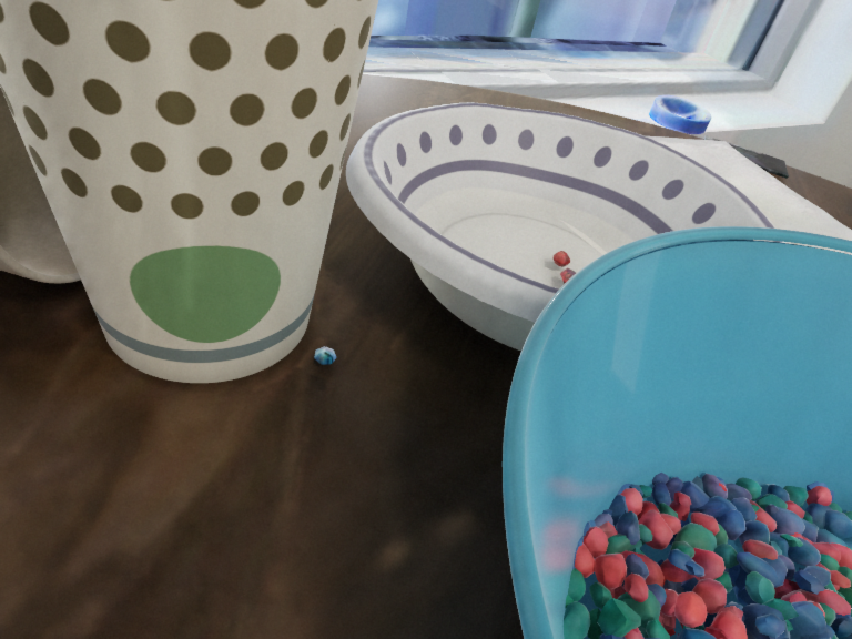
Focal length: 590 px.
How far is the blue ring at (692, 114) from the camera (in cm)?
94.0
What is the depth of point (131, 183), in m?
0.112
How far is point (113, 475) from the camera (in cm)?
13.6
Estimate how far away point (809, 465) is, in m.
0.158
